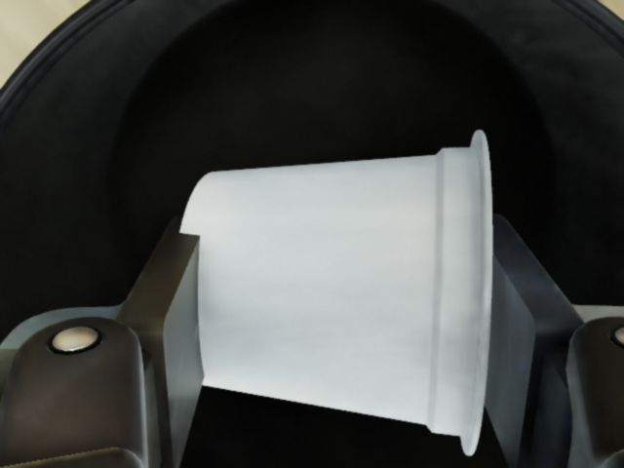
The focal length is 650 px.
The camera sees the surface at 41,148 at a depth of 115 millimetres.
Along the camera's viewing axis, the surface at 583,61 is 108 millimetres out.
The camera sees the surface at 451,423 at a depth of 92 millimetres.
